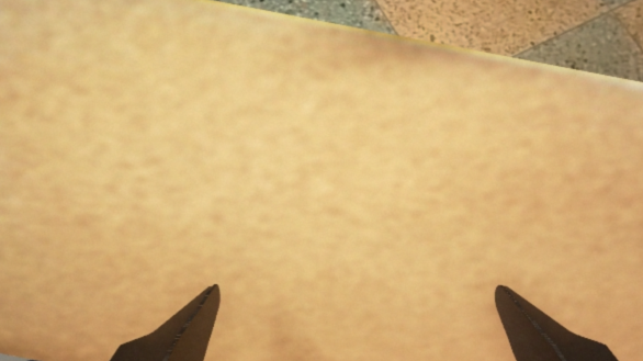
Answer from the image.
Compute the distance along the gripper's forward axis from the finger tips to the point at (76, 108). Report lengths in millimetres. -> 32mm
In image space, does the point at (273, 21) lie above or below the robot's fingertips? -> above
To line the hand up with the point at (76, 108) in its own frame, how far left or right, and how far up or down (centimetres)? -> 9.6cm to the left / 4.9cm up
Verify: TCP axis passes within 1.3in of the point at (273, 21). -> no
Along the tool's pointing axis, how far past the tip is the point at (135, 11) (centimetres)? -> 3.4cm
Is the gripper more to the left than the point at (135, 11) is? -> no
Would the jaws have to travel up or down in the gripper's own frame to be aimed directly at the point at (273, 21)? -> up
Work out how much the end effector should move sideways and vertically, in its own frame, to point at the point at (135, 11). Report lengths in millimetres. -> 70mm to the left / 79mm up
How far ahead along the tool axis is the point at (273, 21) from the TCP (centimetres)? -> 3.0cm
